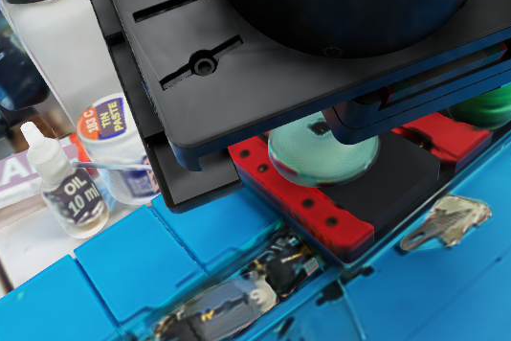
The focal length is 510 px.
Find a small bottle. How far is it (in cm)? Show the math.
Position in the image: (77, 196)
Edge pixels: (46, 203), (89, 176)
Apparent size = √((89 − 46)² + (203 − 176)²) = 51 px
Actual size ≈ 2.2 cm
Depth = focal length × actual size / apparent size = 510 × 2.2 / 51 = 22.0 cm
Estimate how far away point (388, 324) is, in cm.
17.9
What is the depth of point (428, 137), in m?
0.203
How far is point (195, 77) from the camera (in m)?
0.100
